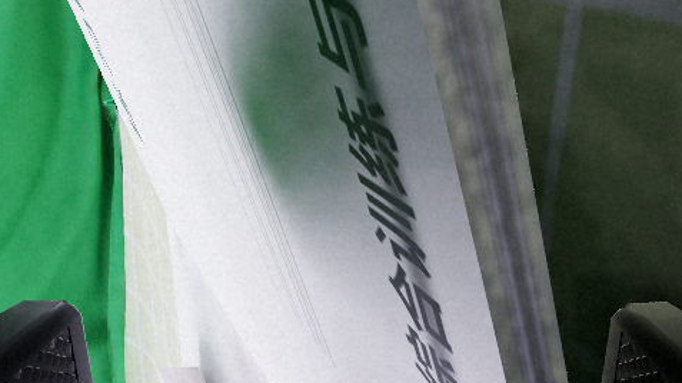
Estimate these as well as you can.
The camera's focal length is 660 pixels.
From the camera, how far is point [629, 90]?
about 0.077 meters
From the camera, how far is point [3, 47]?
about 0.446 meters
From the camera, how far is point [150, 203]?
about 0.416 meters
